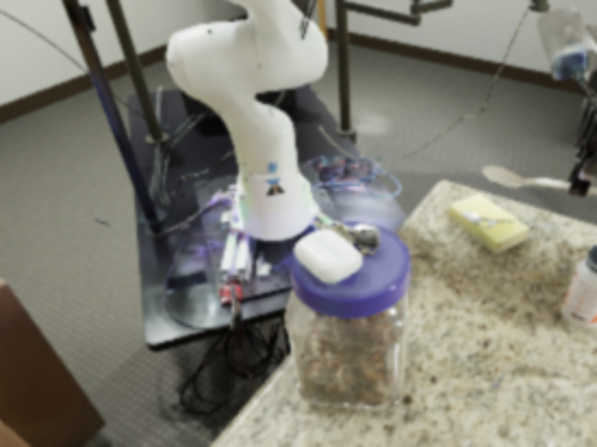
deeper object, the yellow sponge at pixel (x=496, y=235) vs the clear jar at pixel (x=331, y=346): The yellow sponge
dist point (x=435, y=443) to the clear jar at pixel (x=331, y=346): 159 mm
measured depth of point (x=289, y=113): 1647 mm
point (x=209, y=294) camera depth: 1016 mm
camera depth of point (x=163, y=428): 1615 mm
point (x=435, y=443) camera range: 469 mm
